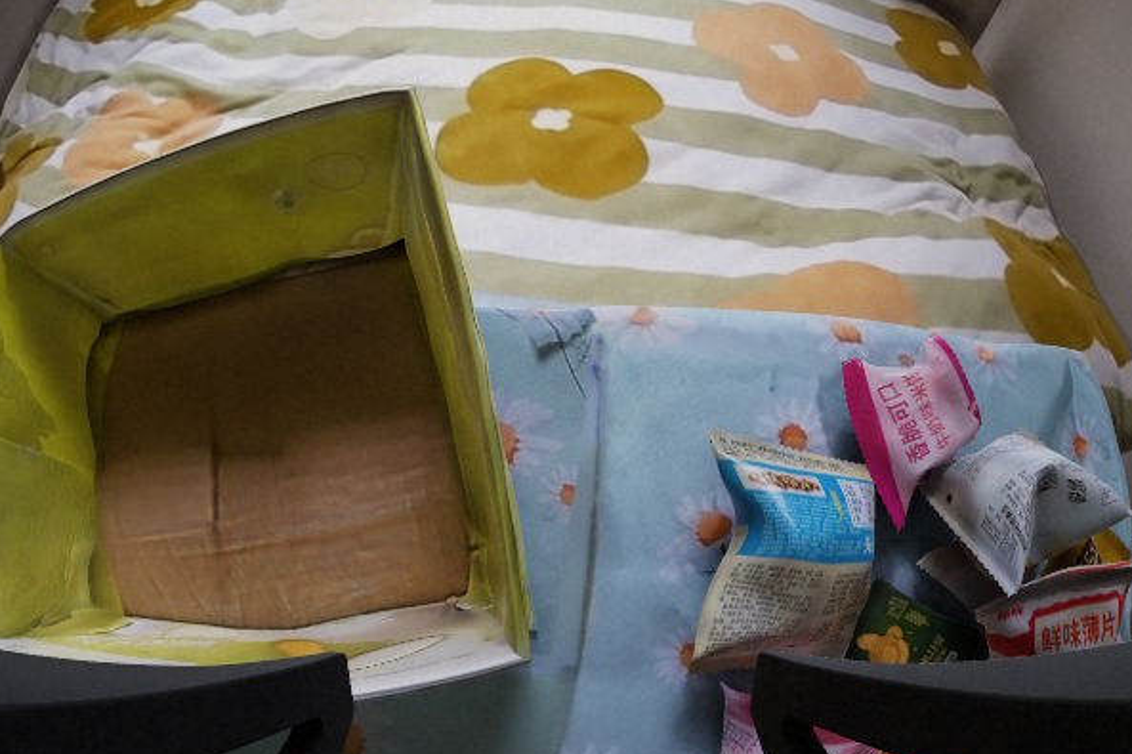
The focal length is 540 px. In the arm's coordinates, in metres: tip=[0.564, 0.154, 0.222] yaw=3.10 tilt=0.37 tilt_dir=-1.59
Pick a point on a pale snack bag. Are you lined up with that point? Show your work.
Pale snack bag: at (1020, 489)
Going straight down, the gripper lands at: (552, 613)
Error right in the picture ≈ 0.244 m
Error up in the picture ≈ 0.034 m
Picture right, in the arm's axes = (cos(yaw), sin(yaw)) = (cos(3.10), sin(3.10)) = (-0.999, 0.042)
Picture up, in the arm's axes = (-sin(yaw), cos(yaw)) = (-0.042, -0.999)
Move = error right · picture right + error up · picture up = 0.244 · (-0.999, 0.042) + 0.034 · (-0.042, -0.999) = (-0.245, -0.024) m
New position = tip + move = (0.564, 0.154) + (-0.245, -0.024) = (0.319, 0.130) m
Length of the move = √((-0.245)² + (-0.024)²) = 0.246 m
Lined up (within 0.02 m)? 0.246 ≥ 0.02, so no
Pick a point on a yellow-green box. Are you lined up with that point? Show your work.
Yellow-green box: at (172, 390)
Going straight down, the gripper lands at: (552, 613)
Error right in the picture ≈ -0.258 m
Error up in the picture ≈ 0.115 m
Picture right, in the arm's axes = (cos(yaw), sin(yaw)) = (cos(3.10), sin(3.10)) = (-0.999, 0.042)
Picture up, in the arm's axes = (-sin(yaw), cos(yaw)) = (-0.042, -0.999)
Move = error right · picture right + error up · picture up = -0.258 · (-0.999, 0.042) + 0.115 · (-0.042, -0.999) = (0.253, -0.126) m
New position = tip + move = (0.564, 0.154) + (0.253, -0.126) = (0.817, 0.028) m
Length of the move = √(0.253² + (-0.126)²) = 0.283 m
Lined up (within 0.02 m)? 0.283 ≥ 0.02, so no
